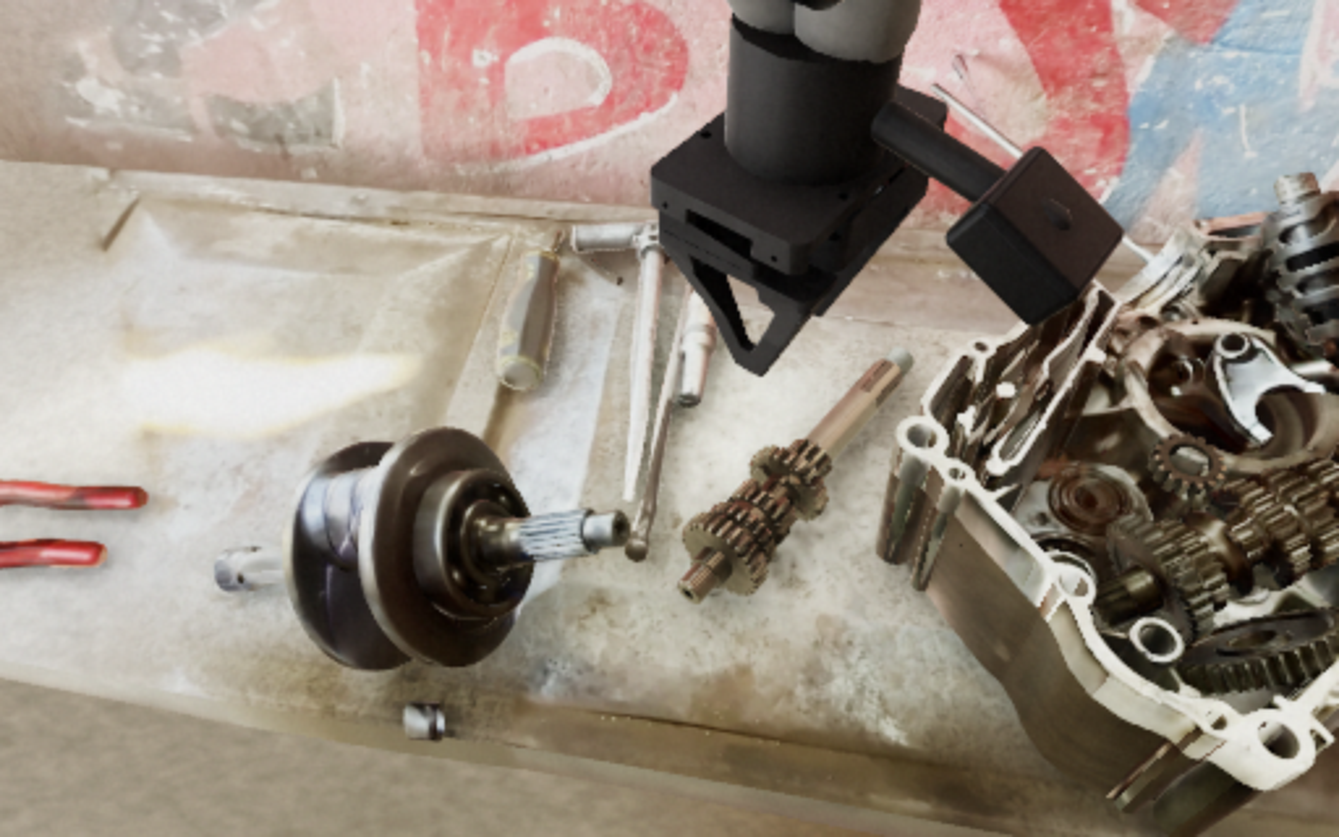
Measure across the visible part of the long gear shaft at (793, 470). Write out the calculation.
Physical size ≈ 4.4 cm
Edge pixels: (767, 444), (826, 503)
Size in the image = sqrt((826 - 767)^2 + (503 - 444)^2) = 83 px
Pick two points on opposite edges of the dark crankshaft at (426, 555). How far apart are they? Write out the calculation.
Physical size ≈ 12.8 cm
Edge pixels: (337, 447), (500, 645)
Size in the image = sqrt((500 - 337)^2 + (645 - 447)^2) = 256 px
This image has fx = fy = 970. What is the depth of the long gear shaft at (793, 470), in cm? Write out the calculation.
Distance = focal length * physical size / size in the image = 970 * 4.4 / 83 = 51.4 cm
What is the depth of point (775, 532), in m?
0.51
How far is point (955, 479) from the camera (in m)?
0.44
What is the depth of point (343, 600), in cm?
46.6
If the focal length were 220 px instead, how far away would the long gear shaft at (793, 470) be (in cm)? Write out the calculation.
Distance = focal length * physical size / size in the image = 220 * 4.4 / 83 = 11.7 cm
